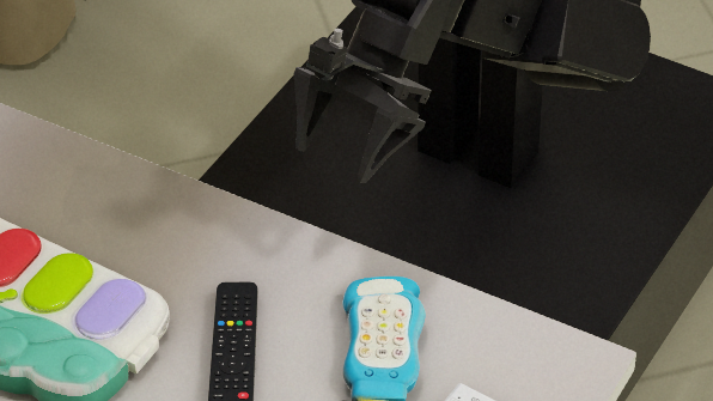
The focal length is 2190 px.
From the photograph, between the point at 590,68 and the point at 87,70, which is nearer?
the point at 590,68

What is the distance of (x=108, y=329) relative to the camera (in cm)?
201.6

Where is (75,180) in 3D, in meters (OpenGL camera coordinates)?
(-0.282, 0.020, -2.200)

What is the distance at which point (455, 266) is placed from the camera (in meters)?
2.837

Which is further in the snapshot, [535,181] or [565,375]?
[535,181]

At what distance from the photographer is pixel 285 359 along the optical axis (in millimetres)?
2029

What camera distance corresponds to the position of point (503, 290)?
2.806 meters

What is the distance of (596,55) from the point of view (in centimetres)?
216.7

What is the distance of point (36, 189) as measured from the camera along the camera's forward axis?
2191mm

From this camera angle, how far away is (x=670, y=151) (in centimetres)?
298.1

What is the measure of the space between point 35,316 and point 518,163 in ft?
3.423

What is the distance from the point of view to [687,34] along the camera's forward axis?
3531 millimetres

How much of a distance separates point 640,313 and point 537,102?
0.311 meters

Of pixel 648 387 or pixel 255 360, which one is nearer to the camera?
pixel 255 360

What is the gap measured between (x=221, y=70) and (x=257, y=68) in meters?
0.057

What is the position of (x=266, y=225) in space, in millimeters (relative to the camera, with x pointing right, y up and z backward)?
(-89, -25, -2151)

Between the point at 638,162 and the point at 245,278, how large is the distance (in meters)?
1.002
